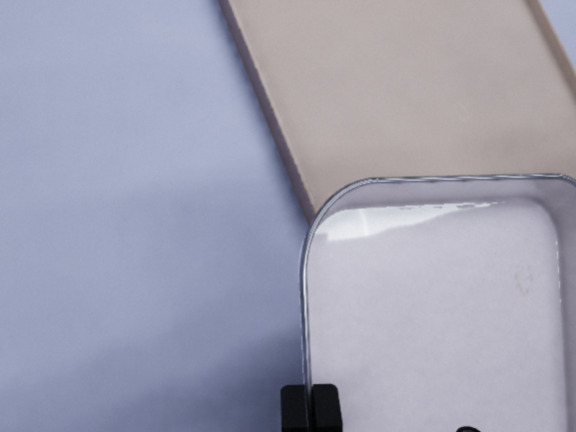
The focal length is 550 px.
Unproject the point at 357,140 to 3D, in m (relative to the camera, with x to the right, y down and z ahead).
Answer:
(0.045, -0.049, 0.353)

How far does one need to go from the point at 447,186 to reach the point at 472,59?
298 millimetres

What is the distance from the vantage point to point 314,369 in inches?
7.60

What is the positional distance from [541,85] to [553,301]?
32.7cm

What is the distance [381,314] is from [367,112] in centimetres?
19.4

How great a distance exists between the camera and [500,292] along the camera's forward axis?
0.769 feet

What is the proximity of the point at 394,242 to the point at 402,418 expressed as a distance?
2.61 inches

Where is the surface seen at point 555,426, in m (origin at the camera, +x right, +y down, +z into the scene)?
(0.118, 0.093, 0.250)

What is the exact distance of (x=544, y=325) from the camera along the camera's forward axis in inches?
9.72

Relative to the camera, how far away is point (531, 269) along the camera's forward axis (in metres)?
0.243

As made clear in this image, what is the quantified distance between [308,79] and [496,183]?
0.165 m

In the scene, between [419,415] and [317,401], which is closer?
[317,401]

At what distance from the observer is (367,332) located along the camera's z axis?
203mm

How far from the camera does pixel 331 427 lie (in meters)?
0.158

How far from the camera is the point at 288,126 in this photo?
32.4cm

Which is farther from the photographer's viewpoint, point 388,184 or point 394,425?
point 394,425

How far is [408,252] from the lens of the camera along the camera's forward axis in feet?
0.696

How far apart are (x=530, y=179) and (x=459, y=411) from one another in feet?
0.317

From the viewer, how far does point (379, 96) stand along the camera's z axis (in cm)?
37.9

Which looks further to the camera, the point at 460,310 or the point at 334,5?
the point at 334,5

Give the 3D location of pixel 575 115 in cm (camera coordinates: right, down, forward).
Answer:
(27.3, -9.6, 52.8)

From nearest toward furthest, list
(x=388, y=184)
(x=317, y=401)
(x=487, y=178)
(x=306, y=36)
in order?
1. (x=317, y=401)
2. (x=388, y=184)
3. (x=487, y=178)
4. (x=306, y=36)

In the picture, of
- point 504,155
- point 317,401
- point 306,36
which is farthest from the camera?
point 504,155
